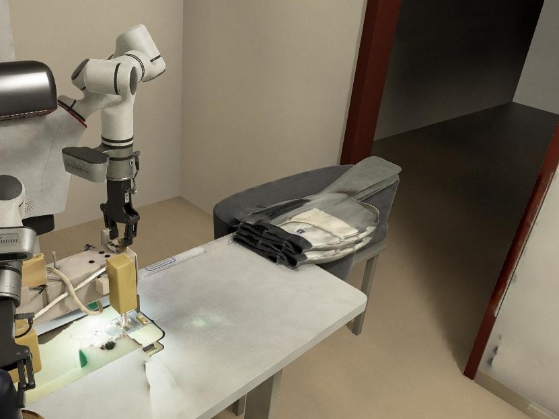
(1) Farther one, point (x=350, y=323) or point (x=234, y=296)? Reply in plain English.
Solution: Point (x=350, y=323), it's more distant.
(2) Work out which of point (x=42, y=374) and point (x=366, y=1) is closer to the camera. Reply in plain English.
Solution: Pretty sure it's point (x=42, y=374).
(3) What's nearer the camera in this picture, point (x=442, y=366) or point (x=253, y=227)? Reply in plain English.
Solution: That would be point (x=253, y=227).
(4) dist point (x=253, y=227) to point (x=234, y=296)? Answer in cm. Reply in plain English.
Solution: Estimated: 31 cm.
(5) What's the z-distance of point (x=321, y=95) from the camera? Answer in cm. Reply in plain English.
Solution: The depth is 252 cm.
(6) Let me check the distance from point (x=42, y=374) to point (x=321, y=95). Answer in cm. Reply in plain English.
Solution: I get 183 cm.
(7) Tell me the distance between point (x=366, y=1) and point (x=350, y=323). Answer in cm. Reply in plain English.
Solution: Close to 149 cm.
